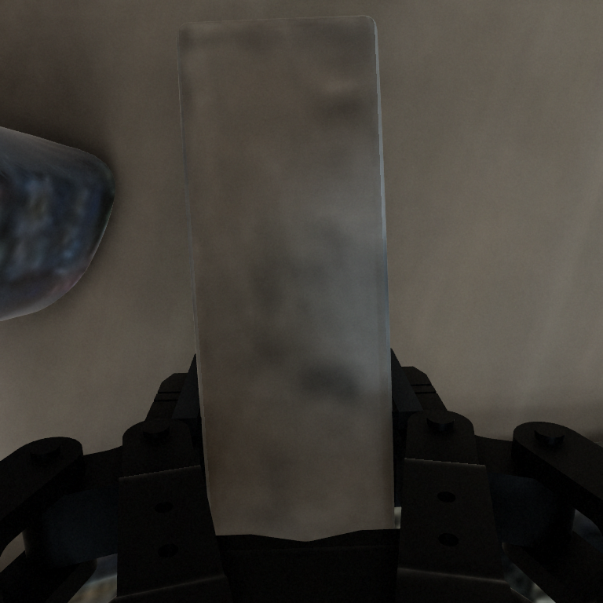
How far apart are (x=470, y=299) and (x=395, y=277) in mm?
31

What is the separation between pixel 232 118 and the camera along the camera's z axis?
0.370ft

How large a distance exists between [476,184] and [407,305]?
0.173 feet

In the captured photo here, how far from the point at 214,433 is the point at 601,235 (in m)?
0.19

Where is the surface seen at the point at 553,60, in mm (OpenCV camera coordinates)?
(93, -90, 230)

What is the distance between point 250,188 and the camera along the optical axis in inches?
4.49

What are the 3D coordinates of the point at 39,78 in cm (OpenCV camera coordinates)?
(-9.4, -8.0, 22.3)

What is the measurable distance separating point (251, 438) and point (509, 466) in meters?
0.05

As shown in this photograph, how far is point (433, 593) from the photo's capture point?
6.5cm

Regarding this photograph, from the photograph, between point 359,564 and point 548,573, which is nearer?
point 359,564

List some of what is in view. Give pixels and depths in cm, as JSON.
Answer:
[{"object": "small white box", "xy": [305, 441], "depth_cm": 12.0}]

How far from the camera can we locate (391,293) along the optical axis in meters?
0.24

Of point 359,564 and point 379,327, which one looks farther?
point 379,327

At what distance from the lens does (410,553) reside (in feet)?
0.24

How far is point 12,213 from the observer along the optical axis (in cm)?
16.4

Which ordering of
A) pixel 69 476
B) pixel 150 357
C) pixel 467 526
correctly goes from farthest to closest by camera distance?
pixel 150 357 > pixel 69 476 > pixel 467 526

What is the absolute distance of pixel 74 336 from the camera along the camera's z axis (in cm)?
23.6

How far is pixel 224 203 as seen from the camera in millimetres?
114
